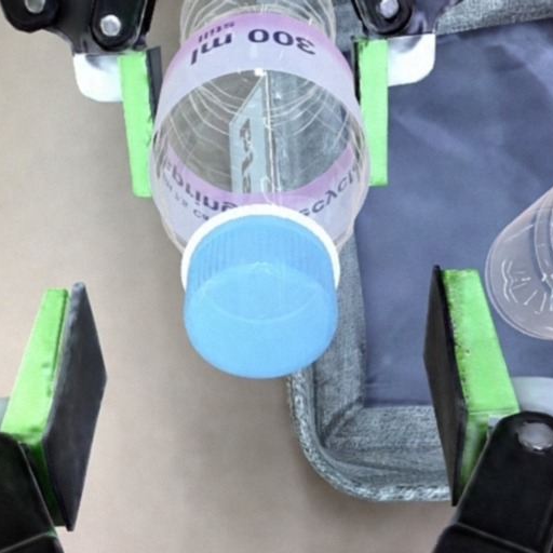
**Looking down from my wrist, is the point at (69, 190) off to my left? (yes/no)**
yes

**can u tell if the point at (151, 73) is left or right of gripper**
left

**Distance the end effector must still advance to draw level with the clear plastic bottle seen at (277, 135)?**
around 30 millimeters

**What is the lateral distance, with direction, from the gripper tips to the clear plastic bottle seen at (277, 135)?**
right: 3 millimeters

